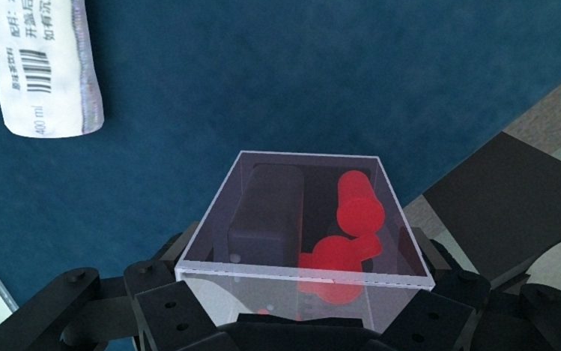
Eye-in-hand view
camera range to the spot at pixel (180, 333) (centimetres) ... 7.0
estimated depth of the spot at pixel (137, 263) (centimetres) ... 10.5
larger camera distance the spot at pixel (487, 206) or the spot at pixel (10, 346) ... spot at pixel (487, 206)
more remote of the spot at pixel (9, 314) and the spot at pixel (38, 65) ... spot at pixel (9, 314)
camera depth of the spot at pixel (504, 155) (centimetres) ... 44.5
